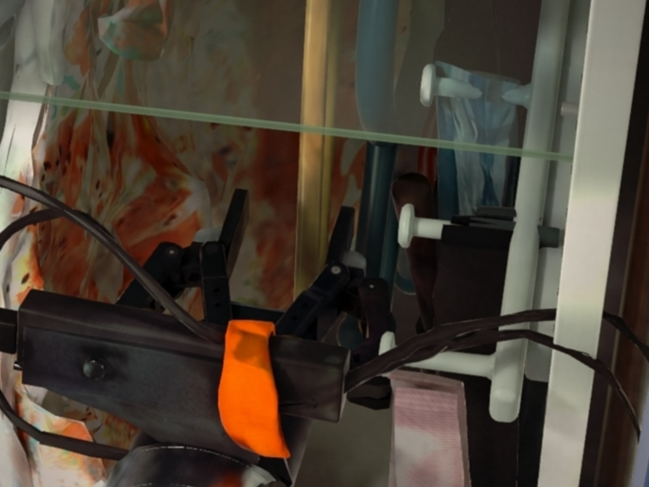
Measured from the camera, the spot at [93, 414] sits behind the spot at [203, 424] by 40 centimeters.
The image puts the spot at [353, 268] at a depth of 123 centimeters.
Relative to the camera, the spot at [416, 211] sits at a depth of 151 centimeters.
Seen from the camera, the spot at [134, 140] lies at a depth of 147 centimeters.
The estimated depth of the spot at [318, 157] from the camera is 131 centimeters.
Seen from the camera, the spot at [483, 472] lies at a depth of 138 centimeters.
